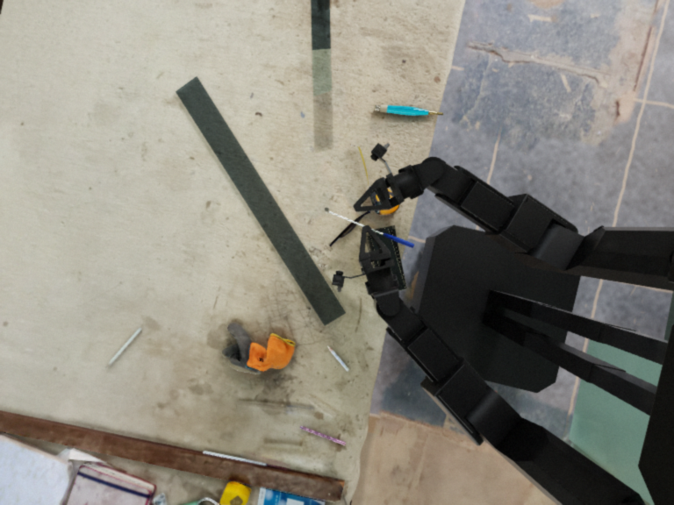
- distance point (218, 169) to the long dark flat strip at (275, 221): 0.205 metres
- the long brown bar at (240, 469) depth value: 0.896 metres
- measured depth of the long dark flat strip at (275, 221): 0.900 metres
